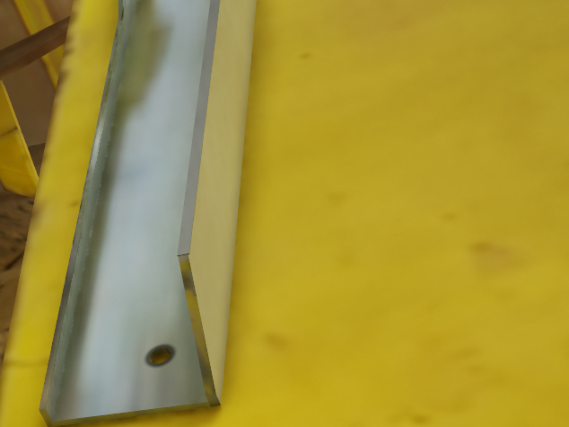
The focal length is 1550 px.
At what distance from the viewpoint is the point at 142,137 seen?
1.185 feet

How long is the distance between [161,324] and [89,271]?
0.028 metres

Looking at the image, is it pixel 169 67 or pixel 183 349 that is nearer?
pixel 183 349

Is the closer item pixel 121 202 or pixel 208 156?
pixel 208 156

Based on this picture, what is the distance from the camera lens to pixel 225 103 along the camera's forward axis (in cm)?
34.0

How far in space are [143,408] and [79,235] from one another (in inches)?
2.19

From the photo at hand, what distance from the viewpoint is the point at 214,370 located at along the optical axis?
287mm

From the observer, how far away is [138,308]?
313 millimetres

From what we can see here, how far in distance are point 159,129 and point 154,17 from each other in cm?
5.2

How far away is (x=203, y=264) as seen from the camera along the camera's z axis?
0.965ft

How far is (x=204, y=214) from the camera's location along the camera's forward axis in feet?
0.992

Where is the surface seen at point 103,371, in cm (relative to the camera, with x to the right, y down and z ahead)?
(-3.5, 3.1, 30.1)

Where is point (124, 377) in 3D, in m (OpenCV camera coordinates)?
(-0.031, 0.032, 0.298)

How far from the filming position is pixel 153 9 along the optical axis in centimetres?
40.7

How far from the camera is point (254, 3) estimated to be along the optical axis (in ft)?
1.296

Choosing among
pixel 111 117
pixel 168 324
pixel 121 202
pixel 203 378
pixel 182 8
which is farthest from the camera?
pixel 182 8

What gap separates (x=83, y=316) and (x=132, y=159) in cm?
5.2
